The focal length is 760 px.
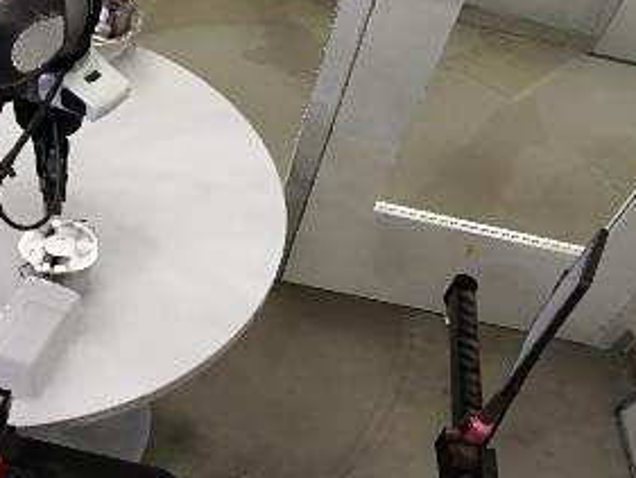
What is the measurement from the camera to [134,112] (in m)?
1.34

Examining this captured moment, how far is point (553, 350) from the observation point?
2217mm

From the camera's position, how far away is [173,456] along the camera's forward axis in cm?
166.2

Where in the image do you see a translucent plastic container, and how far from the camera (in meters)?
[14,347], 0.863 meters

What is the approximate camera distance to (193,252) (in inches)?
44.76

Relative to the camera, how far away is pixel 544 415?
6.687 ft

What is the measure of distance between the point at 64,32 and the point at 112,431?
1.16 meters

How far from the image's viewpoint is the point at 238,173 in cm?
129.2

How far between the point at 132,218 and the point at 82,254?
0.576ft

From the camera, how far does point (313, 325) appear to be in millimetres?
2049

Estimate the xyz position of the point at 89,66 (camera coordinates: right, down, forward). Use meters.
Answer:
(-0.239, -0.177, 0.779)

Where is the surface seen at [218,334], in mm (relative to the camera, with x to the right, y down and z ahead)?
(-142, 134, 1041)

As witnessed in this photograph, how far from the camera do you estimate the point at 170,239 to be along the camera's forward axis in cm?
114.4
